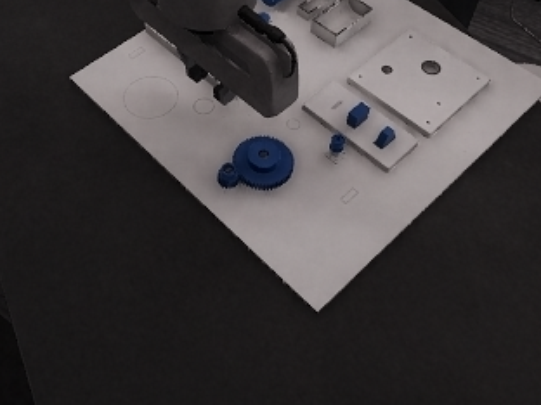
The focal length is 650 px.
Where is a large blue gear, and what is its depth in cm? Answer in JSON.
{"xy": [252, 161], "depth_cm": 64.8}
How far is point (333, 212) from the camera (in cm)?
63.2
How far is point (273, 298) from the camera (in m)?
0.588
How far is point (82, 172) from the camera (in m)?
0.682
